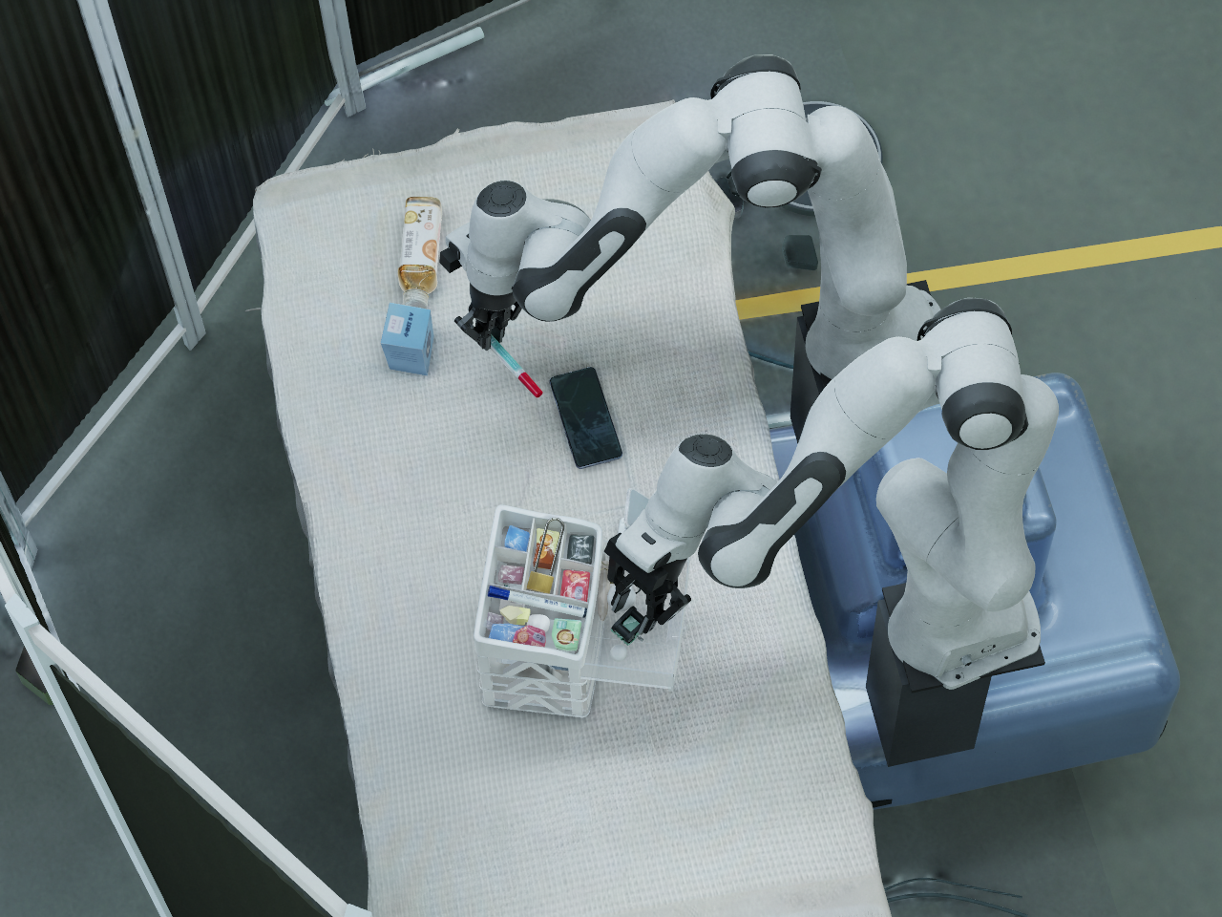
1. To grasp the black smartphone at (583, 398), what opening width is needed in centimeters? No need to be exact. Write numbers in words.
seven centimetres
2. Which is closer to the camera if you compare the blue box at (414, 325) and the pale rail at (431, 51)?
the blue box
